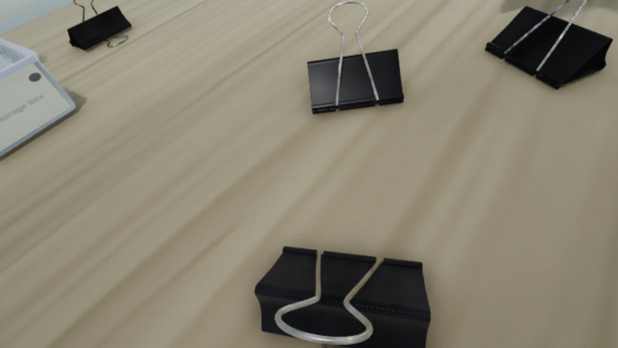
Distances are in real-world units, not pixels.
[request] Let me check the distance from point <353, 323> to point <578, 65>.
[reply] About 166 millimetres
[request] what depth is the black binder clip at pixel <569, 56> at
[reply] About 160 millimetres
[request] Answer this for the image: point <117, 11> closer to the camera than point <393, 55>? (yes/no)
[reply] No
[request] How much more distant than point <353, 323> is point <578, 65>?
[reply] About 63 millimetres
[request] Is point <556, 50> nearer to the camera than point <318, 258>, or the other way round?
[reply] Point <318, 258>
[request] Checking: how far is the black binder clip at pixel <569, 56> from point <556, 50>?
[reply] About 8 millimetres
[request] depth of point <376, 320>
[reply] About 89 millimetres
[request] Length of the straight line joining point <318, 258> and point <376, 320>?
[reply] About 28 millimetres
